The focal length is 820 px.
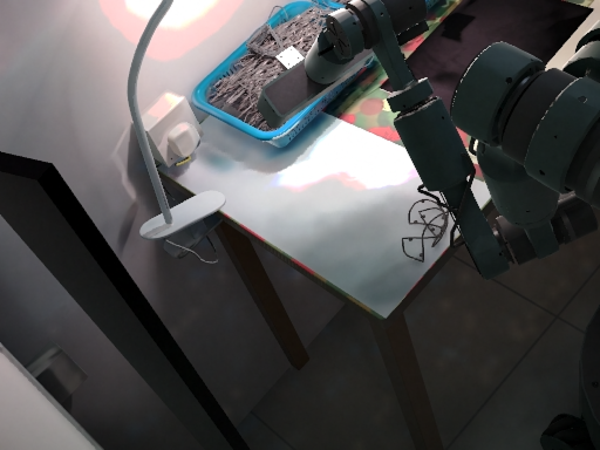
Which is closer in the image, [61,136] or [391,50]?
[391,50]

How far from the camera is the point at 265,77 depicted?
52.05 inches

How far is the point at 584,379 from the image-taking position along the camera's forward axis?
4.773 feet

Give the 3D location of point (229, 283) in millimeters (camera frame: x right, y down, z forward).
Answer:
(-141, 116, 1633)

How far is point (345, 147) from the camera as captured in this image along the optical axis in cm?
127.5

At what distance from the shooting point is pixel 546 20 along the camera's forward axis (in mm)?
1327

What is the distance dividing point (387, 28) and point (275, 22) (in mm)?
588

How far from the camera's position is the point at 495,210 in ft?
6.702

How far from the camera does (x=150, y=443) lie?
165.9 centimetres

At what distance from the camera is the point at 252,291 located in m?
1.661

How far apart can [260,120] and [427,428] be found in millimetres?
646

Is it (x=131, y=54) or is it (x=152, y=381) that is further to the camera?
(x=131, y=54)

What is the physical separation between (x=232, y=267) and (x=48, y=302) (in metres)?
0.408

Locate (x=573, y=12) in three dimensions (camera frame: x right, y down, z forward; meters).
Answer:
(0.442, -0.343, 1.322)

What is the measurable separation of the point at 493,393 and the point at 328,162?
30.19 inches

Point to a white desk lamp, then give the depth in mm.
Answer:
(179,223), 1243 mm

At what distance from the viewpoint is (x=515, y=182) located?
71.1 centimetres

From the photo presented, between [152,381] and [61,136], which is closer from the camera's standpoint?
[152,381]
